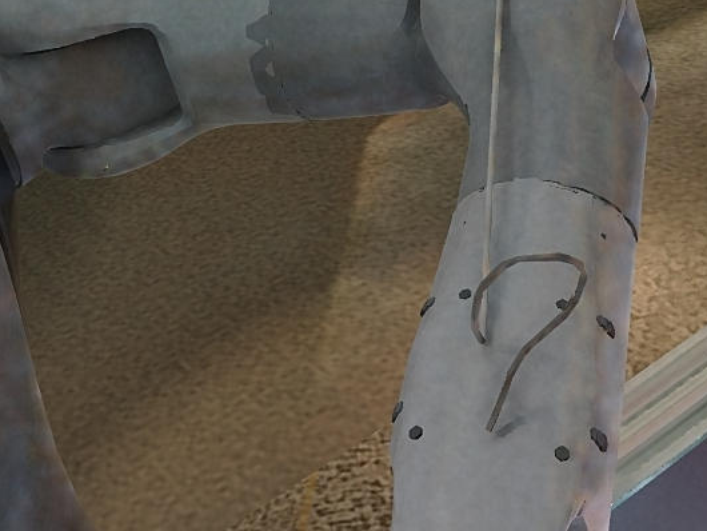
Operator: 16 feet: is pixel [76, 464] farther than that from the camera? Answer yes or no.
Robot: No
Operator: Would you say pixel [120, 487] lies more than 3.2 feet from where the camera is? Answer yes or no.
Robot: Yes
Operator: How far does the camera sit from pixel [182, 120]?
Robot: About 2.3 feet
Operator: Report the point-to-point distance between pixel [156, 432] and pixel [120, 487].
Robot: About 0.5 feet
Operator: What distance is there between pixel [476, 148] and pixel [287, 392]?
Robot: About 5.6 feet
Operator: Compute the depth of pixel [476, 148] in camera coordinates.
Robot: About 1.8 feet
